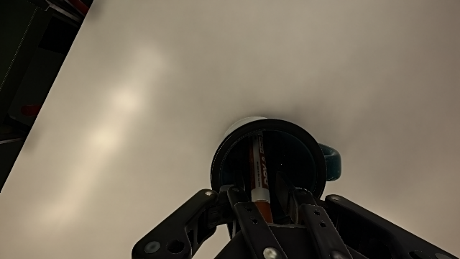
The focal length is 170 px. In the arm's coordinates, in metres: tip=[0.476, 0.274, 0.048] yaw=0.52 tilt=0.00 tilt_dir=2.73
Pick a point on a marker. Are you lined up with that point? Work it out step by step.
Marker: at (256, 137)
Spot straight below the gripper: (254, 171)
Offset right in the image ≈ 0.002 m
Offset up in the image ≈ 0.036 m
Image right, in the arm's axes = (cos(yaw), sin(yaw)) = (cos(0.52), sin(0.52)) = (0.868, 0.497)
Image up, in the arm's axes = (-sin(yaw), cos(yaw)) = (-0.497, 0.868)
Move = offset right * image right + offset up * image up = 0.002 * (0.868, 0.497) + 0.036 * (-0.497, 0.868) = (-0.016, 0.032) m
Goal = tip + move = (0.476, 0.274) + (-0.016, 0.032) = (0.460, 0.306) m
Distance to move = sqrt((-0.016)^2 + 0.032^2) = 0.036 m
Lined up (within 0.02 m)? 0.036 >= 0.02, so no
